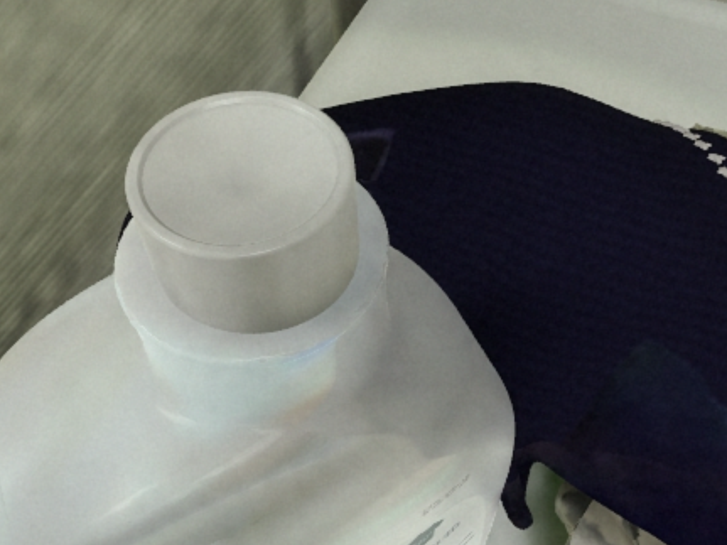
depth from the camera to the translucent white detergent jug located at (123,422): 19.1cm
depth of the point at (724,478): 29.7cm
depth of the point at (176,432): 18.6cm
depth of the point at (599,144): 31.3cm
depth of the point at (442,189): 33.8cm
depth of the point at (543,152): 31.2cm
